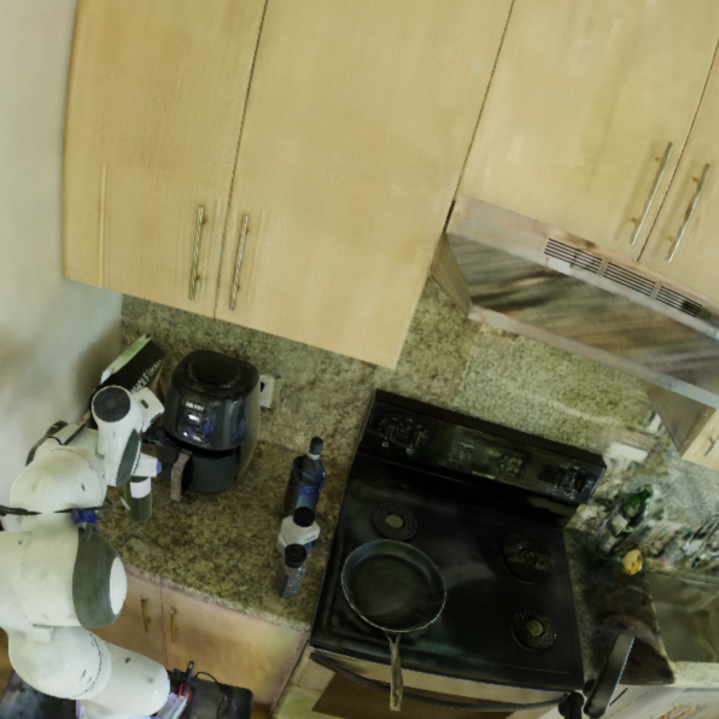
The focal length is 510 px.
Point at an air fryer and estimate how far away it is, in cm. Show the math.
Pixel: (214, 457)
Edge pixels: (189, 490), (229, 355)
Size in pixels = √((229 - 189)² + (490 - 355)²) = 141 px
True size ≈ 40.1 cm
Depth = focal length × true size / size in pixels = 510 × 40.1 / 141 = 145.0 cm
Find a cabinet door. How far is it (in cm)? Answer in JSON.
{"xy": [134, 83], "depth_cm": 82.4}
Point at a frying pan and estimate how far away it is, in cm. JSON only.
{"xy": [375, 573], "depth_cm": 125.5}
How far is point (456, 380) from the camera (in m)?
1.399
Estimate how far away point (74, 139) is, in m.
0.904
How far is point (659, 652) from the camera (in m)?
1.217
